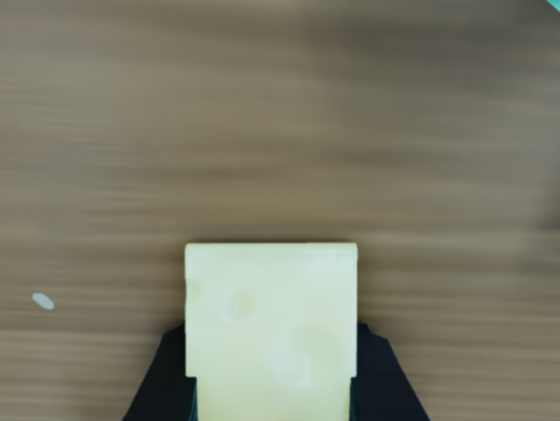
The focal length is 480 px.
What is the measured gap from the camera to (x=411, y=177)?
0.093 m

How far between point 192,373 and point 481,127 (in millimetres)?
75

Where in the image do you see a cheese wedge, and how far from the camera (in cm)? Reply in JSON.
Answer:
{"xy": [260, 371], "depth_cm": 10.3}

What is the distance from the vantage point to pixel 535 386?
0.459 ft

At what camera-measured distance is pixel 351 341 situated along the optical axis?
0.337 ft

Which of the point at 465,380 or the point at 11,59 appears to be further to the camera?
the point at 465,380

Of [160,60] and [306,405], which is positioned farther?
[306,405]

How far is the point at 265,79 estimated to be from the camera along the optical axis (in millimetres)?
80

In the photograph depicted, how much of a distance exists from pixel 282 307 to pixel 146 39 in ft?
0.192

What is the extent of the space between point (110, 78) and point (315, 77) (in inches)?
1.36

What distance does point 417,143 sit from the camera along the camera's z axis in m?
0.089

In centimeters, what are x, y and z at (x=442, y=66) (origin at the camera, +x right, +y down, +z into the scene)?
(2.7, -2.4, 7.9)

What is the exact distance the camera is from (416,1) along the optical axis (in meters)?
0.073

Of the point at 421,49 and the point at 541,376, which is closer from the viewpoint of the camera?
the point at 421,49

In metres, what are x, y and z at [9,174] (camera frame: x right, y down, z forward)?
(-0.052, -0.007, 0.091)

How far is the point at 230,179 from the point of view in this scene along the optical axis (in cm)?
9.3

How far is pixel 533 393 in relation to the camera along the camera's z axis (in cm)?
14.2

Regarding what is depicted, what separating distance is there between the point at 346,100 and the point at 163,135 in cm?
3.3
